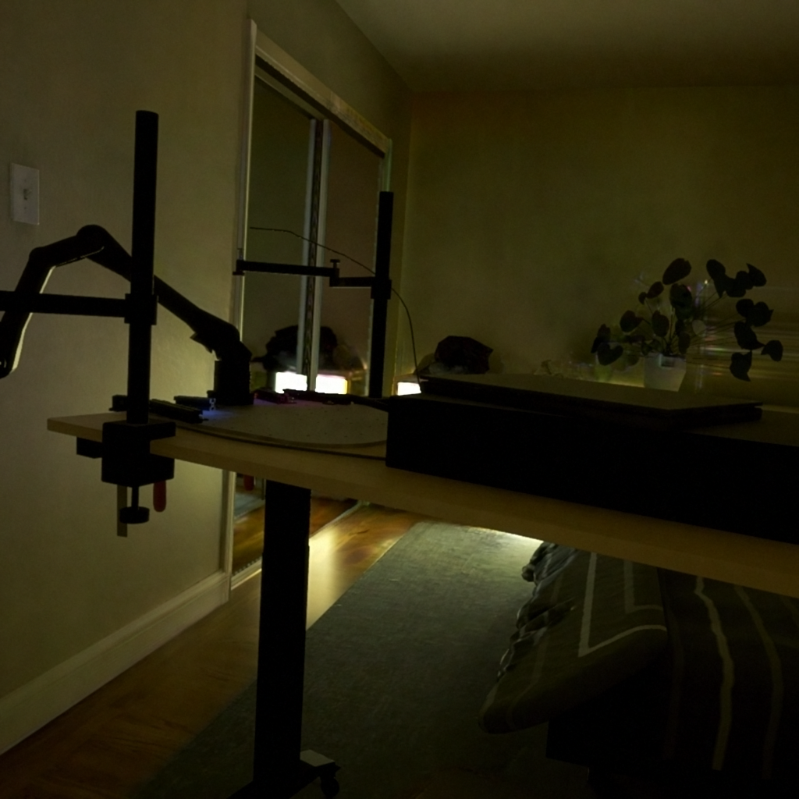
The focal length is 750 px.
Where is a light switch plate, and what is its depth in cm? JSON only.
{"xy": [26, 214], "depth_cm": 170.4}
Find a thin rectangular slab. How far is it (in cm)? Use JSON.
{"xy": [634, 401], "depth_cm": 77.8}
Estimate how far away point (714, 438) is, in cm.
71.1
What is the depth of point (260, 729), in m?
1.515
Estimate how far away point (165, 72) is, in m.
2.155
